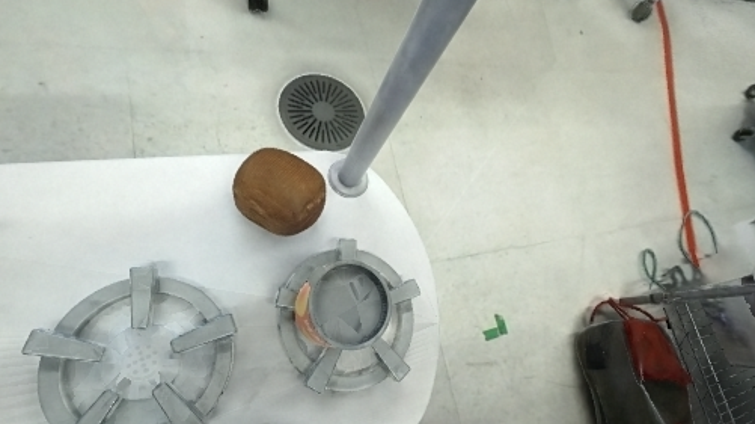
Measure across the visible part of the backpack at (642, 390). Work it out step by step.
True size ≈ 24.0 cm
Endpoints: (593, 404), (689, 378)
Size in pixels = √((689 − 593)² + (404 − 378)²) = 99 px
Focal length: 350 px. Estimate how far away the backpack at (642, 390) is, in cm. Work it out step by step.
Distance = focal length × true size ÷ size in pixels = 350 × 24.0 ÷ 99 = 84.8 cm
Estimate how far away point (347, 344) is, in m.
0.251
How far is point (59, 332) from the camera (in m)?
0.253
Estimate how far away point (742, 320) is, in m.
0.841
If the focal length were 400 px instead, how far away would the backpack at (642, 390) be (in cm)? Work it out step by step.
Distance = focal length × true size ÷ size in pixels = 400 × 24.0 ÷ 99 = 97.0 cm
